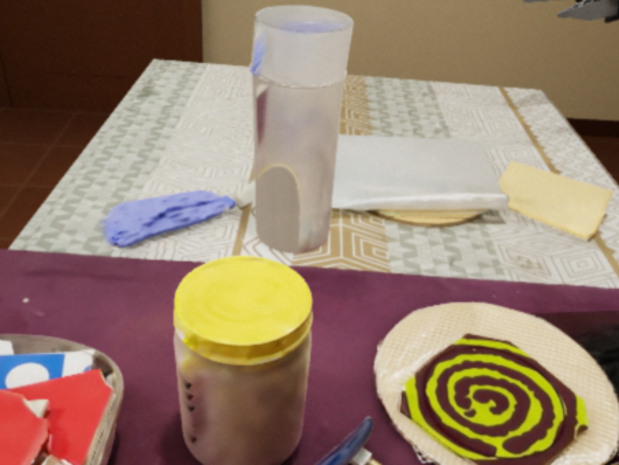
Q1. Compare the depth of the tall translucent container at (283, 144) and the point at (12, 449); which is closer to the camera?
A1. The point at (12, 449).

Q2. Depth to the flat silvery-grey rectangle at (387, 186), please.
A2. 75.0 centimetres.

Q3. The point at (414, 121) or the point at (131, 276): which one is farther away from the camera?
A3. The point at (414, 121).

